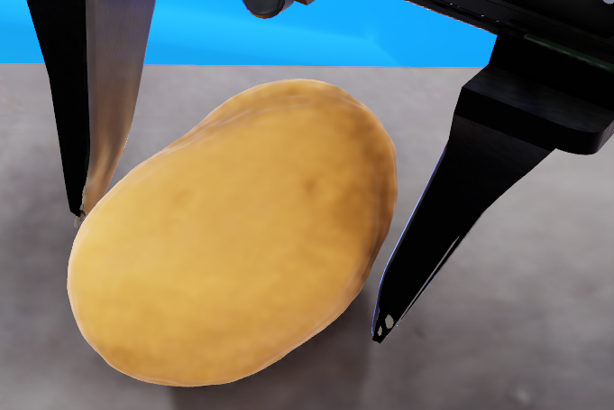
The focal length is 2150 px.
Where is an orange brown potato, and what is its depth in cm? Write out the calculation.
Position in the image: (227, 279)
Endpoints: (93, 347), (387, 132)
Apparent span = sqrt((387 - 93)^2 + (347 - 132)^2) = 364 px
Real span: about 8.5 cm
Distance = focal length * real span / apparent span = 2150 * 8.5 / 364 = 50.2 cm
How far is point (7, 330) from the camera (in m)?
0.52
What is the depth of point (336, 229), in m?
0.47
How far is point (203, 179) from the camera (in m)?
0.47
